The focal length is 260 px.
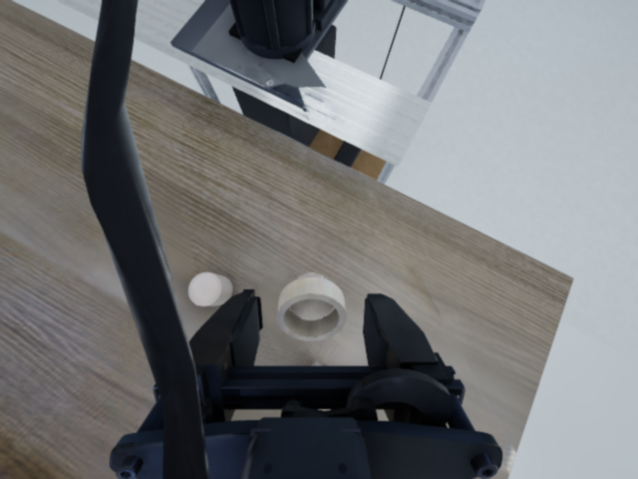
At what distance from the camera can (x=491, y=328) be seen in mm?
246

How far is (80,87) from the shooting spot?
0.30m

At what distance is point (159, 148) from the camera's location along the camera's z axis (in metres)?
0.29

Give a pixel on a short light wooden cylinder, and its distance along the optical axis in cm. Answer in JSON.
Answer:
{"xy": [215, 284], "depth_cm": 22.5}

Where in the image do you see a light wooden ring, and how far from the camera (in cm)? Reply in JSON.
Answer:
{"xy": [300, 287], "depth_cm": 15.0}

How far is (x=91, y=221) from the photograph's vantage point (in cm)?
26.9

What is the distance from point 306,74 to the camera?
0.29 metres

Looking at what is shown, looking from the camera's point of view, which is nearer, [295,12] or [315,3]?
[295,12]

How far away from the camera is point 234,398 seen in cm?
8.8

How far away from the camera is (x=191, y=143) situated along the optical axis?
28.9 centimetres

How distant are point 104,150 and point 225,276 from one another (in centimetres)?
24.5

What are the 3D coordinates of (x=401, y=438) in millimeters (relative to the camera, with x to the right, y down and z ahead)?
(21, 50, 66)

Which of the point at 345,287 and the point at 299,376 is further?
the point at 345,287

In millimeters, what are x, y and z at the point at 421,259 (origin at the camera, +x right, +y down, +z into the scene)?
(101, 20, 261)

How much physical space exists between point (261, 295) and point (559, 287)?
0.29 metres

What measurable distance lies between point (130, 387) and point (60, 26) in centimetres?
43.2

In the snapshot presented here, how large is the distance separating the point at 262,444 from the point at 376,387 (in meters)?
0.03

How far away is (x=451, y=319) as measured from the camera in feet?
0.81

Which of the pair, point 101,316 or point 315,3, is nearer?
point 101,316
